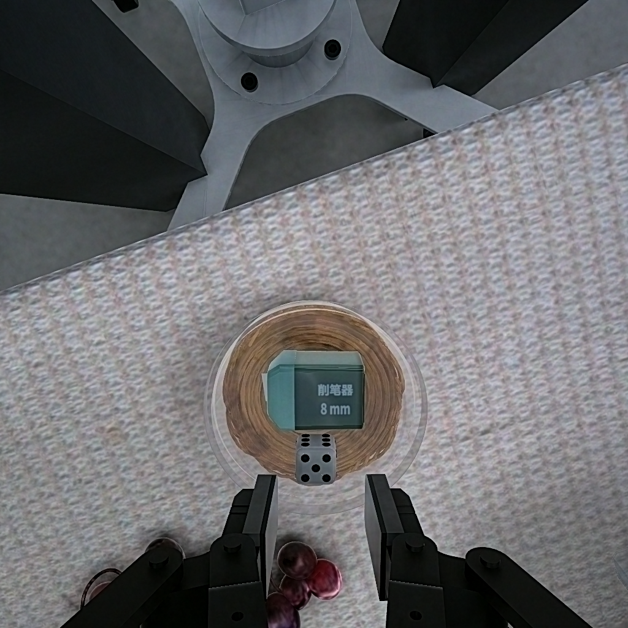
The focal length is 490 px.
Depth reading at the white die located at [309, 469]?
Roughly 17.9 centimetres from the viewpoint.
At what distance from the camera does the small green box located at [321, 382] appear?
Roughly 16.5 centimetres from the viewpoint.
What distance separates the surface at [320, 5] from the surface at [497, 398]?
About 50.4 centimetres apart.
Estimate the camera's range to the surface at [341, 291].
25.0 centimetres, roughly.
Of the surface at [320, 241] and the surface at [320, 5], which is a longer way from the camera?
Probably the surface at [320, 5].
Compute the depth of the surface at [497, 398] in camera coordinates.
Depth: 26.0 centimetres.
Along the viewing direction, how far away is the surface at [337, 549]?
Roughly 27.5 centimetres from the viewpoint.
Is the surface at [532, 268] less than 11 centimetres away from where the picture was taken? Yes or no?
no
